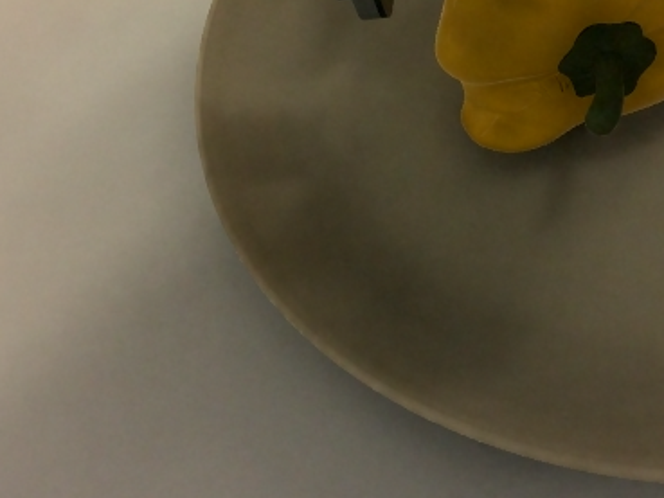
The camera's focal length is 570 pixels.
**Question:** What's the depth of the spot at pixel (58, 387) in this frame?
**Answer:** about 17.2 centimetres

**Question:** Distance of the spot at pixel (526, 209) relative to the spot at pixel (384, 392)?
**Answer:** about 5.9 centimetres

**Question:** Work out how far the spot at pixel (526, 209) is from the camera's viewpoint.
**Answer:** about 13.5 centimetres

**Question:** Please determine how far apart the spot at pixel (655, 58) and the spot at pixel (58, 387) are.
**Answer:** about 17.3 centimetres

**Question:** The spot at pixel (155, 358) is how far from the camera?
**Answer:** about 16.4 centimetres

**Question:** How far into the scene is the spot at pixel (655, 58), counting from the camera?
**Answer:** about 10.7 centimetres

**Question:** What's the range from the camera to the spot at pixel (384, 392)?
**Answer:** about 10.6 centimetres

**Question:** how far away is the spot at pixel (452, 444) from the spot at pixel (155, 358)
**Answer:** about 8.4 centimetres

